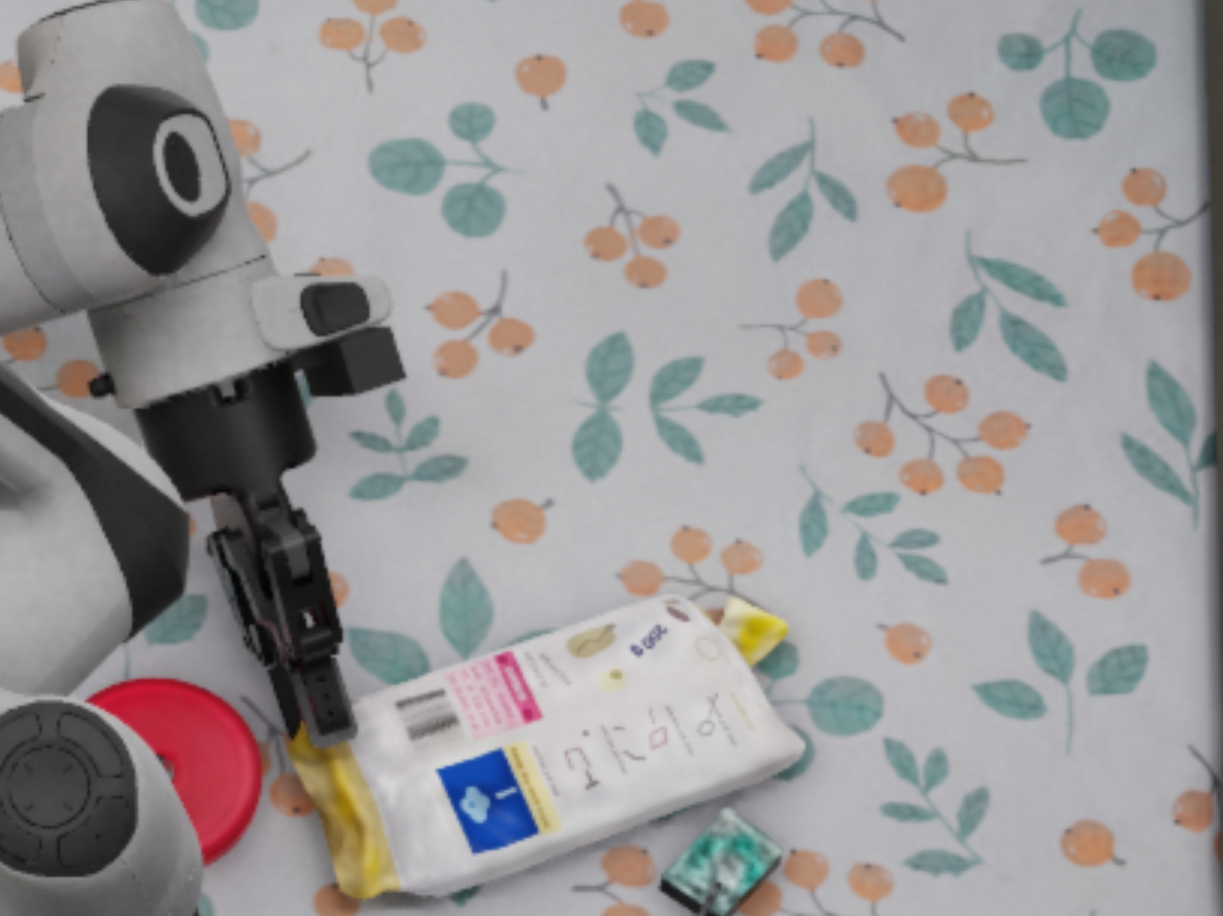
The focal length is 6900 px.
1. the depth at the small green box at (x=752, y=854)?
3.15 m.
2. Could you tell me the width of the small green box at (x=752, y=854)?
0.05 m.
